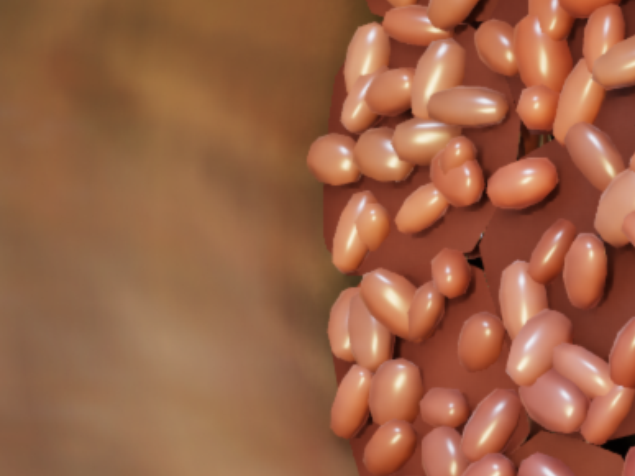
Input: Let me know the depth of the spot at 18,370.
Output: 213 millimetres
Input: How far back from the lens is the spot at 141,345?
Output: 228 millimetres
Input: What's the z-distance of the spot at 379,270 from the camera?
Output: 236 millimetres
Input: How far does the camera sit from the spot at 66,360?
Output: 219 millimetres
Input: Could you estimate how far the spot at 514,386 is from the camera?
Output: 223 millimetres
Input: What's the z-distance of the spot at 314,457 from the camera?
Output: 239 millimetres
Input: Tell me the distance between the spot at 379,270 and the spot at 314,457.
Output: 28 millimetres
Input: Less than 100 millimetres between the lens and the spot at 128,79? Reply YES or NO.
Output: NO
